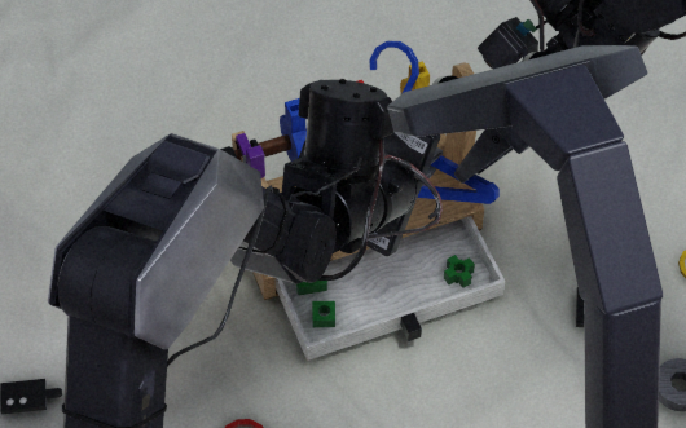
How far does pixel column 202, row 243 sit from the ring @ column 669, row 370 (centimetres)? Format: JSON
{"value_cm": 69}

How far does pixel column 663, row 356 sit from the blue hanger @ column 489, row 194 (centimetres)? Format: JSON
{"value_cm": 32}

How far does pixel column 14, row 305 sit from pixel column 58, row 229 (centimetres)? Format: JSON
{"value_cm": 10}

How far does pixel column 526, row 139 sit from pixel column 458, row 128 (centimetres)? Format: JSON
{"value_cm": 4}

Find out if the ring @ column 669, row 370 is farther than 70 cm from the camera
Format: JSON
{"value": true}

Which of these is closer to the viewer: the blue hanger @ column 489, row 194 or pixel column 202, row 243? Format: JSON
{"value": "pixel column 202, row 243"}

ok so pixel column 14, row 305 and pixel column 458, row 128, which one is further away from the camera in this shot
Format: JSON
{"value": "pixel column 14, row 305"}

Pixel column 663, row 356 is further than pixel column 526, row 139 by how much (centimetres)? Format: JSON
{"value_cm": 69}

